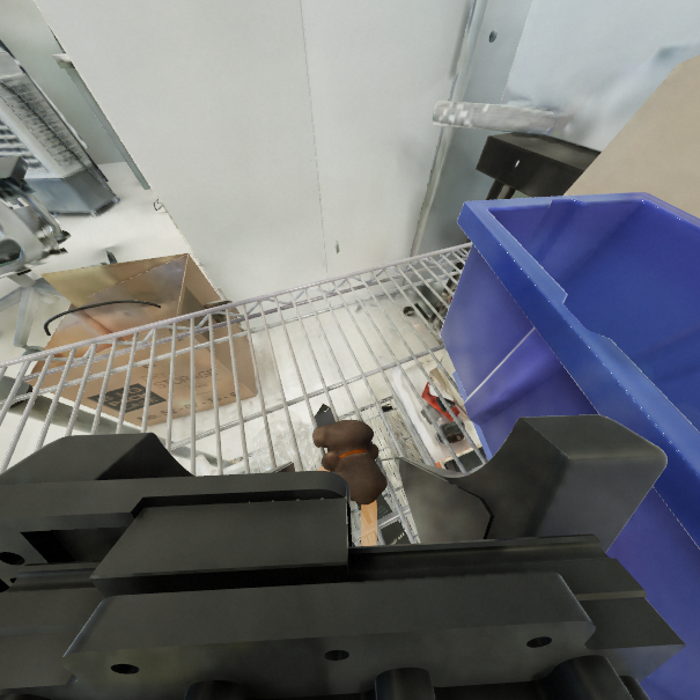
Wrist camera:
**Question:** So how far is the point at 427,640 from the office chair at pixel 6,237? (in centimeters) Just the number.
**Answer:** 155.0

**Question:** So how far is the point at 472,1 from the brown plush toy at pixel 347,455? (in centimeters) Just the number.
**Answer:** 107.4

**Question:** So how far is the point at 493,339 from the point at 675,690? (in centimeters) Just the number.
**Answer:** 14.7

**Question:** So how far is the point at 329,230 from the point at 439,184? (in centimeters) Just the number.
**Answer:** 48.4

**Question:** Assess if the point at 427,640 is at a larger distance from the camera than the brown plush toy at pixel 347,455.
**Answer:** No

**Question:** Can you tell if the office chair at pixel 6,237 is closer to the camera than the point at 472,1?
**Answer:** No

